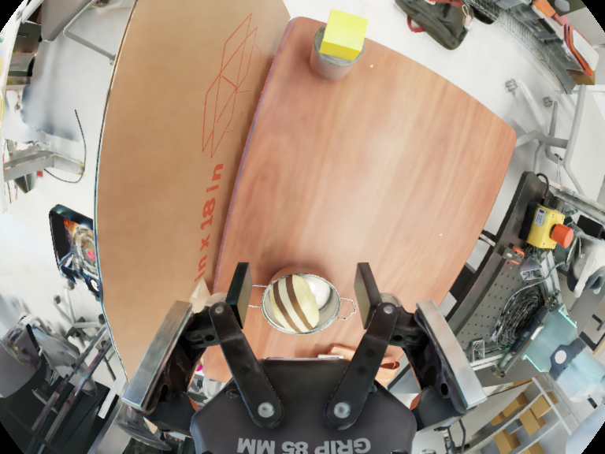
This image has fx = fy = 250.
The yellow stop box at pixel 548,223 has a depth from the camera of 28.6 centimetres.
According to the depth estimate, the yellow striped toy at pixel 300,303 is 24.3 centimetres from the camera.
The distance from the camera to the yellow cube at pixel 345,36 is 13.9 centimetres.
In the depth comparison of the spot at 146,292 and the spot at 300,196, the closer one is the spot at 146,292.
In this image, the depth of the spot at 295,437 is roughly 6.2 centimetres.
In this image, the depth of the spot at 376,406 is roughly 7.1 centimetres.
